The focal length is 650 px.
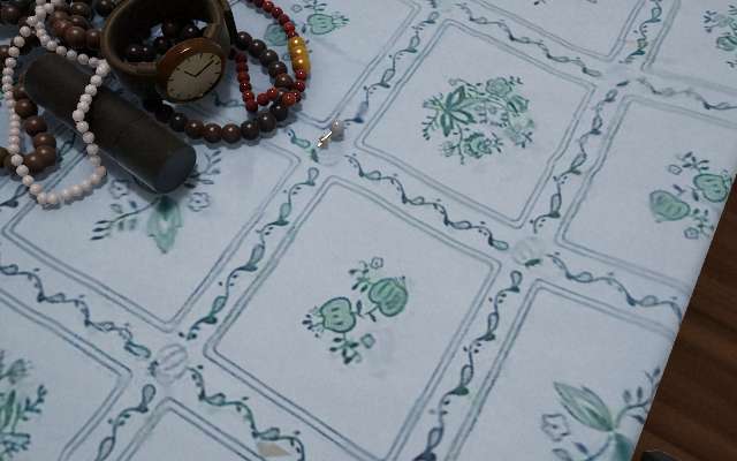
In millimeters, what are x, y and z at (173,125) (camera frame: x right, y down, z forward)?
(-76, -41, 256)

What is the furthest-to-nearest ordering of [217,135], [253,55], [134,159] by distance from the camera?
[253,55], [217,135], [134,159]

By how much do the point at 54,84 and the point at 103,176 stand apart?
0.04 meters

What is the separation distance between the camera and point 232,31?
26.8 cm

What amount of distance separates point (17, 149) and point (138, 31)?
68mm

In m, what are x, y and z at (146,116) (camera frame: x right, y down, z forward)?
(-0.082, -0.042, 0.243)

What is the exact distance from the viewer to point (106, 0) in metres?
0.28

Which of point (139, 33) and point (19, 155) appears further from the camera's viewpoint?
point (139, 33)

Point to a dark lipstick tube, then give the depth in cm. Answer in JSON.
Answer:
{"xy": [105, 121], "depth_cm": 23.7}

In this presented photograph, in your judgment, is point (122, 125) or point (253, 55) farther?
point (253, 55)

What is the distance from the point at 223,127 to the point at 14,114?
81mm

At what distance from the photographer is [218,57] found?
0.26m

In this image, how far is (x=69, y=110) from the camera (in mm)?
242

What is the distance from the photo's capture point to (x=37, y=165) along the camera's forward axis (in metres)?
0.24

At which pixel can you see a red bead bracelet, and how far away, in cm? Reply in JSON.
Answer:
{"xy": [297, 58], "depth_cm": 27.3}

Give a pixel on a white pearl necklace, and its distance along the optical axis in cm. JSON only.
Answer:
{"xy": [78, 114], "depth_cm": 23.1}

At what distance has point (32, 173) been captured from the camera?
24.5cm

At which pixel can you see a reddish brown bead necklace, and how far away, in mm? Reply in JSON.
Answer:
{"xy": [43, 148], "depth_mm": 245}

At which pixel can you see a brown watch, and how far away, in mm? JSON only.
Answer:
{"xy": [210, 53], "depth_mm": 250}

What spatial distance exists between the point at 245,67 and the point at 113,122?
62mm

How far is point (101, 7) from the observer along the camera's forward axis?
28.1cm

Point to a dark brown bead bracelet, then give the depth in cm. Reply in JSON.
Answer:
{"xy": [179, 122], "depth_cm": 25.6}

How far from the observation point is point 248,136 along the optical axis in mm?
257
